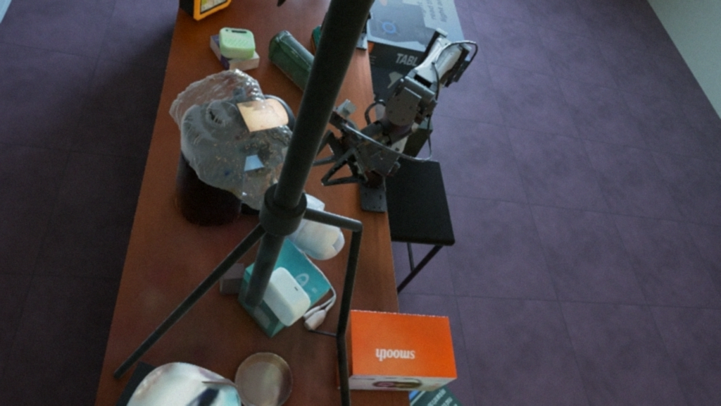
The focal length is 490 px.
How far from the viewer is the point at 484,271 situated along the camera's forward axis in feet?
8.342

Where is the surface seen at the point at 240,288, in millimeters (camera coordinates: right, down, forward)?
(-251, 179, 1031)

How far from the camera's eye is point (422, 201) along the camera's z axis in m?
1.910

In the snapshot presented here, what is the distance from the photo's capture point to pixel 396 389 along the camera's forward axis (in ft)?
3.394

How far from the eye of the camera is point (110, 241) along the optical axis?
2042 mm

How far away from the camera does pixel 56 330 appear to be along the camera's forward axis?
1.809 m

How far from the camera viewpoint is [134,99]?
96.65 inches

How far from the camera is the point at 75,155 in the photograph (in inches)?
86.64

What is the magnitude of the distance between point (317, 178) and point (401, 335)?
1.572 feet

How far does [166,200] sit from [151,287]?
0.688ft

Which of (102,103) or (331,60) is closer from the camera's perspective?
(331,60)

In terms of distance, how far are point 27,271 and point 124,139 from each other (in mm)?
722

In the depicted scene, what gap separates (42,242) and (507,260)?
2.151 m

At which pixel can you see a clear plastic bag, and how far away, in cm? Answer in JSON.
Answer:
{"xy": [246, 165], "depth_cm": 93.2}

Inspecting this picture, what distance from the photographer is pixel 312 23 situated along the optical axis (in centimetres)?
160.6

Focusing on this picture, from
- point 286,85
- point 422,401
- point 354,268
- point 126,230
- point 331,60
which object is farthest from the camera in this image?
point 126,230

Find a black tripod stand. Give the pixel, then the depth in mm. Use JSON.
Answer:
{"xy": [281, 213], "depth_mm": 590}

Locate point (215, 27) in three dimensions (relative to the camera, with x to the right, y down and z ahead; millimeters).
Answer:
(-428, -517, 1461)

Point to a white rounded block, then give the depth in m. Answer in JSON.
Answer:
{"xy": [286, 300], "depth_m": 0.810}

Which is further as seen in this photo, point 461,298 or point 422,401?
point 461,298
